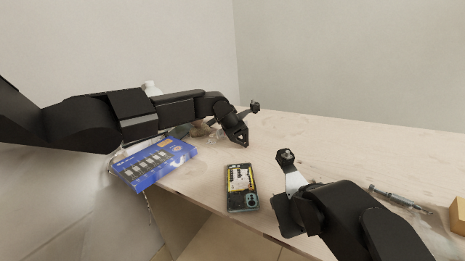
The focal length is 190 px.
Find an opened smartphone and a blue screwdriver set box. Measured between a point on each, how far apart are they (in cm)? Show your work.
Opened smartphone: at (240, 188), depth ~ 46.5 cm
Blue screwdriver set box: at (144, 165), depth ~ 55.2 cm
Offset across the image ~ 28.2 cm
Depth offset = 55.2 - 46.5 = 8.7 cm
Straight-line distance = sqrt(offset across the image**2 + depth offset**2) = sqrt(28.2**2 + 8.7**2) = 29.5 cm
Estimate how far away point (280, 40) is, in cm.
106.7
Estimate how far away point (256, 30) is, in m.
1.11
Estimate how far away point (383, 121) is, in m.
0.99
